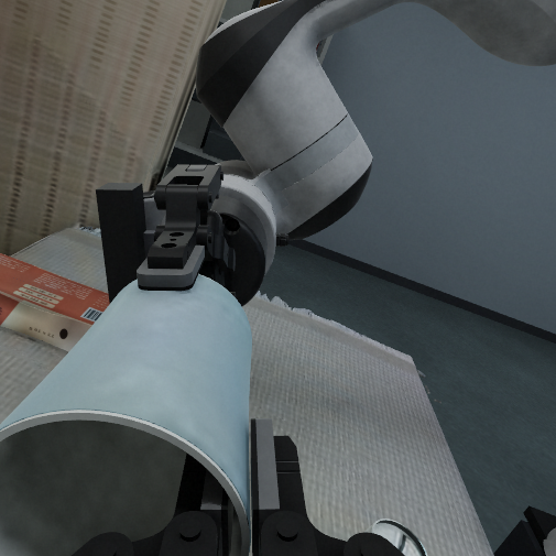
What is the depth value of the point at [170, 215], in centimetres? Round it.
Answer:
Maybe 21 cm.
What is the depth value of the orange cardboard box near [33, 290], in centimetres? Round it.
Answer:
Maybe 56 cm.
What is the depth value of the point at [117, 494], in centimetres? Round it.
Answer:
Maybe 17 cm.
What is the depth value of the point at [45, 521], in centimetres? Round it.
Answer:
Maybe 14 cm.
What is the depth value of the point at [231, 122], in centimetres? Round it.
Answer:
Maybe 38 cm.
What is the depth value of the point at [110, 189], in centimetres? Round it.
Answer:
Maybe 31 cm.
